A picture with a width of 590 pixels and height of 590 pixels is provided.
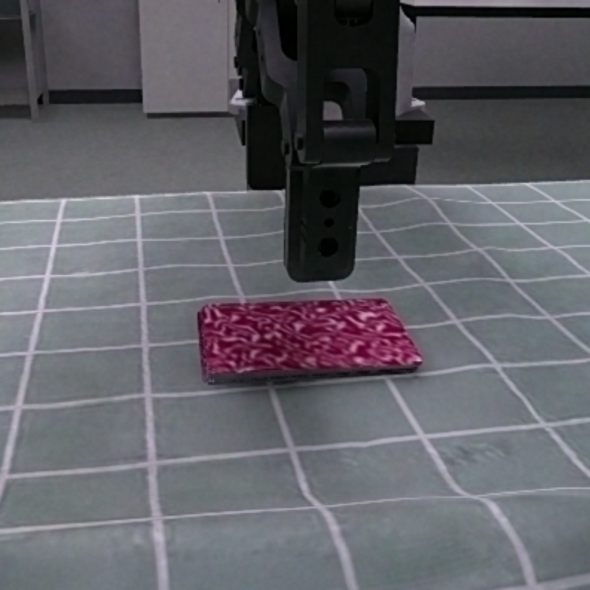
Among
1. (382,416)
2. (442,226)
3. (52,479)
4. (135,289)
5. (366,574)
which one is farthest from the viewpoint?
(442,226)

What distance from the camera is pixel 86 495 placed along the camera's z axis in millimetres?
226

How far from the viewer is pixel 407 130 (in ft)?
2.073

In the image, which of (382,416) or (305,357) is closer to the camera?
(382,416)

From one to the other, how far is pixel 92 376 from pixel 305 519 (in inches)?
4.66

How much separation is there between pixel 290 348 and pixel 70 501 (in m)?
0.111

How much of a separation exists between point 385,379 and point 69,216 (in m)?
0.242

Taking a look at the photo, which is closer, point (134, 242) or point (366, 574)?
point (366, 574)

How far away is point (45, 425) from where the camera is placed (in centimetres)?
25.8

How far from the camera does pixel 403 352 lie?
11.91 inches

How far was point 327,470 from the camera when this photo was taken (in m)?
0.245

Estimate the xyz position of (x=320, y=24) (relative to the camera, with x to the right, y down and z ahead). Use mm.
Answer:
(6, -68, 176)

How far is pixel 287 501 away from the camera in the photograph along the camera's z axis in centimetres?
22.5

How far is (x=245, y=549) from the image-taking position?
7.80 inches

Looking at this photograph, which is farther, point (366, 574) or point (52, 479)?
point (52, 479)

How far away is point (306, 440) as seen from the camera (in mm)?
258

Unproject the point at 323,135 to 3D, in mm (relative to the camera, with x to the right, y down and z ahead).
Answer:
(7, -42, 187)

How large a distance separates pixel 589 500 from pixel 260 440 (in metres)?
0.104

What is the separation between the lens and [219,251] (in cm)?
40.3

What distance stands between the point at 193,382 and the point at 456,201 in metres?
0.265

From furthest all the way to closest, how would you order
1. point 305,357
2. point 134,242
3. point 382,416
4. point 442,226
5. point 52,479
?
point 442,226 > point 134,242 > point 305,357 > point 382,416 > point 52,479

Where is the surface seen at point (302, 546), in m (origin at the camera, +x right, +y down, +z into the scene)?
(0.002, 0.067, 0.200)

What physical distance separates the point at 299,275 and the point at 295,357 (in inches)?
2.84
